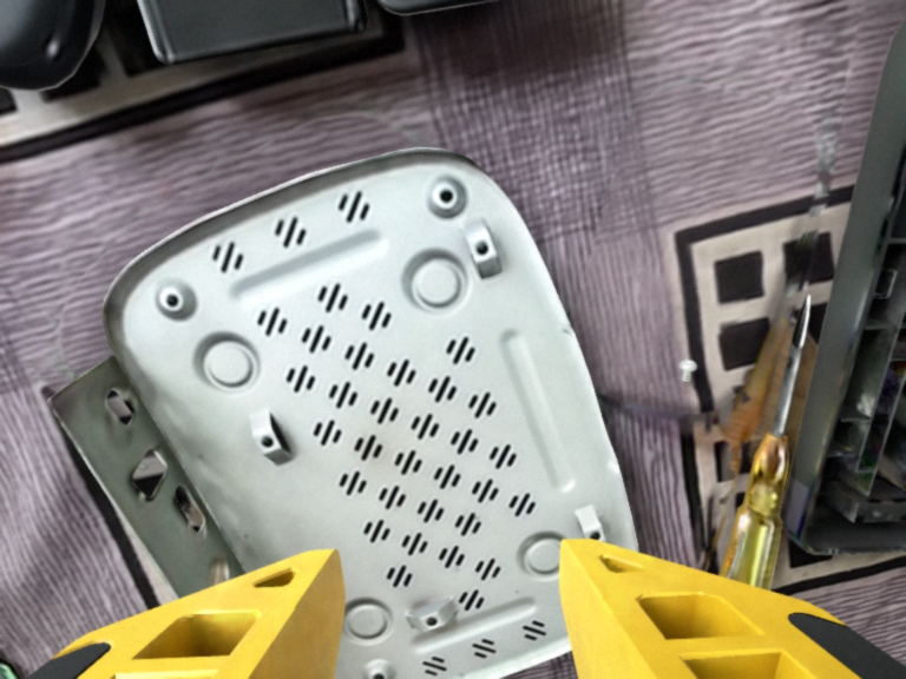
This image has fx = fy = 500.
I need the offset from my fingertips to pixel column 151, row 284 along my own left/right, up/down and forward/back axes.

Estimate: 7.9 centimeters to the left, 3.6 centimeters up and 6.3 centimeters forward.

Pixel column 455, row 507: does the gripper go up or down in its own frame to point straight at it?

For pointing at pixel column 455, row 507, the required vertical shift in gripper coordinates is down.

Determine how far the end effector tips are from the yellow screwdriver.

It measures 11.9 centimeters.

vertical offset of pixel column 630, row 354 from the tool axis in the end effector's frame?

A correction of 1.2 centimeters up.

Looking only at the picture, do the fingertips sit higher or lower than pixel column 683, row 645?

The fingertips are higher in the picture.

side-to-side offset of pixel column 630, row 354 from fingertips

5.6 centimeters to the right, approximately.

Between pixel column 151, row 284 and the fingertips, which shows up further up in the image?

Pixel column 151, row 284 is further up in the image.

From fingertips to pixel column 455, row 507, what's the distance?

6.8 centimeters.

